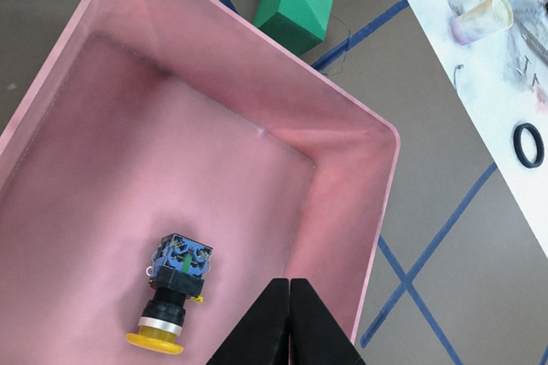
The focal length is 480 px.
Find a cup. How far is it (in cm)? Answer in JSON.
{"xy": [470, 24], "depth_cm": 74.1}
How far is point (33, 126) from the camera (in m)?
0.300
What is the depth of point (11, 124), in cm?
22.9
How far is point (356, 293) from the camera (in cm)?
33.8
